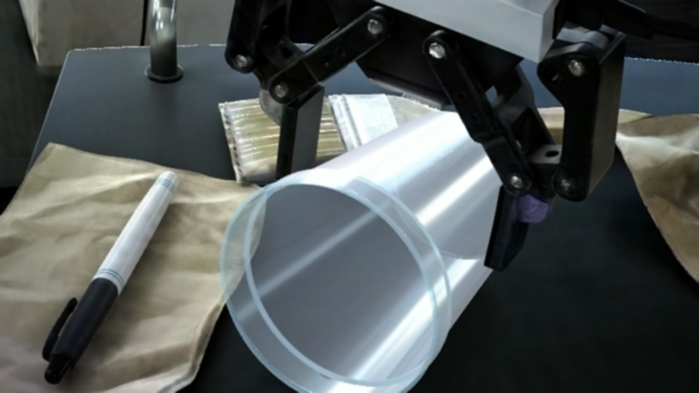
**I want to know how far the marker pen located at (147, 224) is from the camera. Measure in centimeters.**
About 67.2 cm.

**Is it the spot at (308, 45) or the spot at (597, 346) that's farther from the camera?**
The spot at (308, 45).

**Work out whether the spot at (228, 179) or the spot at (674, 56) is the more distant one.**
The spot at (674, 56).

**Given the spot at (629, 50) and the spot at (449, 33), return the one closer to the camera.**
The spot at (449, 33).

